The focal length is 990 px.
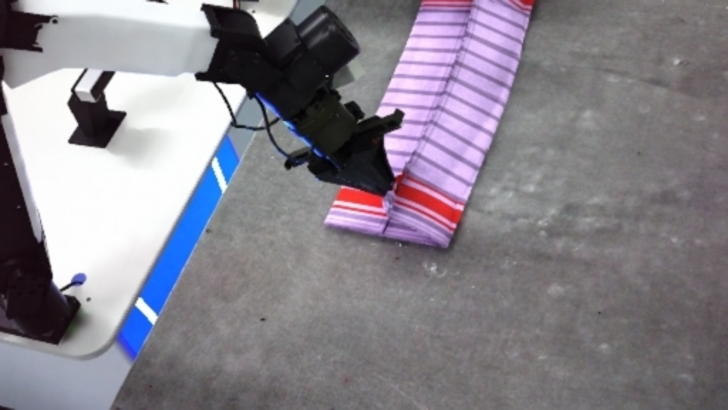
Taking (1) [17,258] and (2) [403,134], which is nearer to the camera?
(1) [17,258]

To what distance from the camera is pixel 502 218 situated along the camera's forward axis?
1.121m

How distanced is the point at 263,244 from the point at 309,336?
15.0 centimetres

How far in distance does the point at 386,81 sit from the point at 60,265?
18.72 inches

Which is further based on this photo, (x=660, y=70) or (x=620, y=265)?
(x=660, y=70)

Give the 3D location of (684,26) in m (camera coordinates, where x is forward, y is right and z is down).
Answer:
(1.252, 0.406, -0.226)

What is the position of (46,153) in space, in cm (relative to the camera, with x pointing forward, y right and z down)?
(135.0, -43.4, -7.1)

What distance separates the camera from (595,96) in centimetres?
121.0

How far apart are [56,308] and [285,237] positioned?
27.2 cm

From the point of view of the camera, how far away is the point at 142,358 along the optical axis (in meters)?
1.106

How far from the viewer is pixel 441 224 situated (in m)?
1.115

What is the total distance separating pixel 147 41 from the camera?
0.907 meters

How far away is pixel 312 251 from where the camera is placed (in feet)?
3.776

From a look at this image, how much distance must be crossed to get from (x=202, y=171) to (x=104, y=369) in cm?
41.6

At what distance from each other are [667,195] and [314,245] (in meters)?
0.402

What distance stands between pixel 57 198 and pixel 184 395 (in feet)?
1.224

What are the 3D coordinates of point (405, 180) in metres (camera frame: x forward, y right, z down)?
(1.131, 0.048, -0.028)

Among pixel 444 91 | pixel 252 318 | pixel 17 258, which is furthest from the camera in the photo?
pixel 444 91

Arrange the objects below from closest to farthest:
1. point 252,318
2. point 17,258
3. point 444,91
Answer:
1. point 17,258
2. point 252,318
3. point 444,91

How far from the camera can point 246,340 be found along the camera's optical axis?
3.577ft

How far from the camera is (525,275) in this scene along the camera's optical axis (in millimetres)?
1066

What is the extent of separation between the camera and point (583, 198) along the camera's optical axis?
1115 millimetres

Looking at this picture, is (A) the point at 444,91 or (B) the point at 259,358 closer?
(B) the point at 259,358
